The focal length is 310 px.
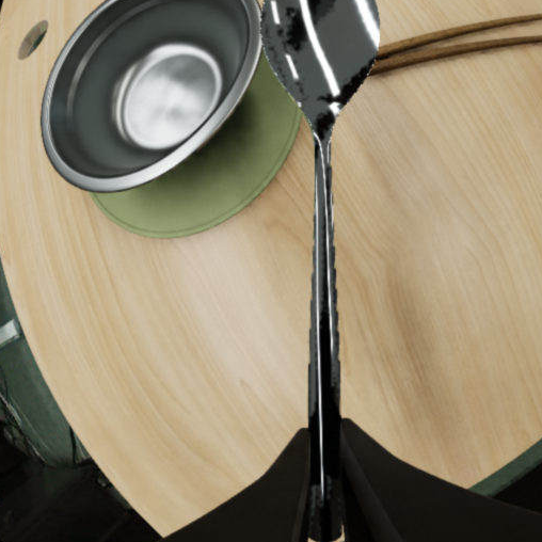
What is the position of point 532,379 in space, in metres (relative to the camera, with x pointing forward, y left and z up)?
(0.149, -0.177, -0.086)

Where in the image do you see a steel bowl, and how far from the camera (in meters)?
[126, 98], 0.166 meters

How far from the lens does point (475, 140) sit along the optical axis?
142 mm

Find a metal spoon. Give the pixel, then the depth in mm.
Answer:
[322,25], 69 mm

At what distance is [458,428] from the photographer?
0.526 feet

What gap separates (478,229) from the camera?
0.485ft

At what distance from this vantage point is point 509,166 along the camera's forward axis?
14.0cm

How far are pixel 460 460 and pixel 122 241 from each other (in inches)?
10.83

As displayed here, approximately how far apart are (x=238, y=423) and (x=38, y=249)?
0.638 ft

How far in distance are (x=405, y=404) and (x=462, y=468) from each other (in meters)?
0.09

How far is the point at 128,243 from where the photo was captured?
7.10 inches

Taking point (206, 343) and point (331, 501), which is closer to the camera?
point (331, 501)

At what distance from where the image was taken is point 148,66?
0.533 feet

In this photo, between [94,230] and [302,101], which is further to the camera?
[94,230]

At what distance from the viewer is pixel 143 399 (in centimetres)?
19.0

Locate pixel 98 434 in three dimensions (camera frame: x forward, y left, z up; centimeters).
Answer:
(20.2, 14.4, -13.8)

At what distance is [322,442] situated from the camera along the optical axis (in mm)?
74

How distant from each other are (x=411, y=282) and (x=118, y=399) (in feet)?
0.70

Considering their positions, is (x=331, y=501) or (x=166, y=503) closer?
(x=331, y=501)
